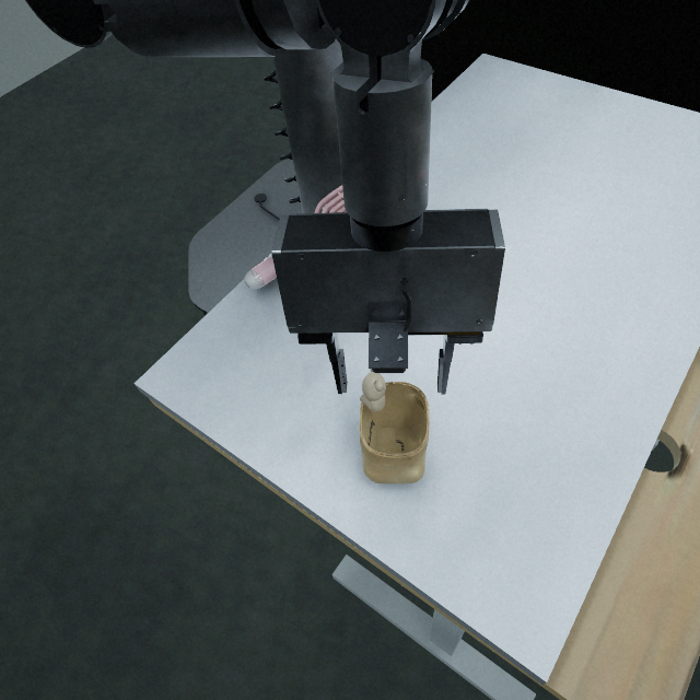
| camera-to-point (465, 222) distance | 37.3cm |
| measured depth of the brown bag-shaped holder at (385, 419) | 57.6cm |
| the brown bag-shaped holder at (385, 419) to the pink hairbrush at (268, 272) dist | 23.8cm |
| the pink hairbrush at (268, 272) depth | 68.9cm |
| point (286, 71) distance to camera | 83.2cm |
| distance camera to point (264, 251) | 121.5cm |
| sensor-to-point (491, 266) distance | 36.3cm |
